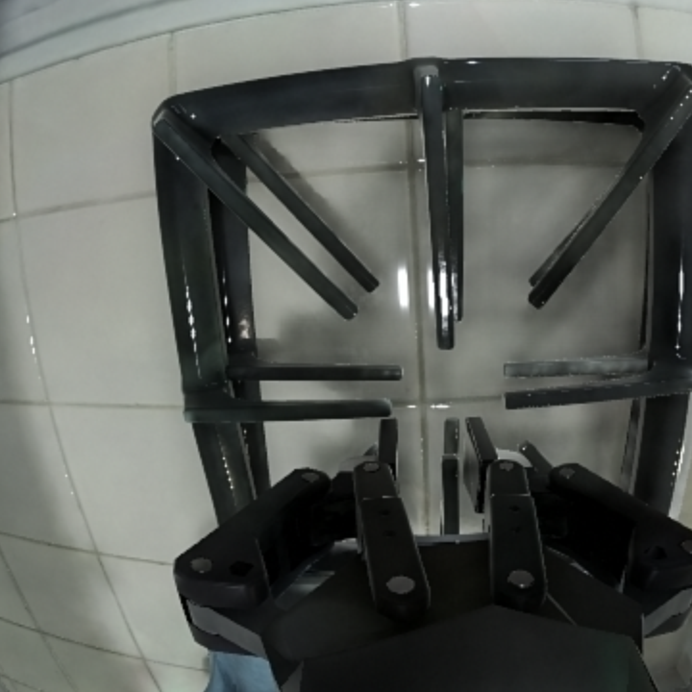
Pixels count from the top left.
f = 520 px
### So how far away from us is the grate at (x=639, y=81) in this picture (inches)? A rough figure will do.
6 inches.

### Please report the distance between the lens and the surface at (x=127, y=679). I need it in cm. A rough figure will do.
36 centimeters.

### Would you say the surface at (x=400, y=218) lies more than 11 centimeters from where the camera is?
Yes.

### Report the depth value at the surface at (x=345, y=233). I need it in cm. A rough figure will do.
23 centimeters.

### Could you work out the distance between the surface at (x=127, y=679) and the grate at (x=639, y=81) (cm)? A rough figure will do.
53 centimeters.

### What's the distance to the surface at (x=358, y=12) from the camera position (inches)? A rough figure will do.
8 inches.

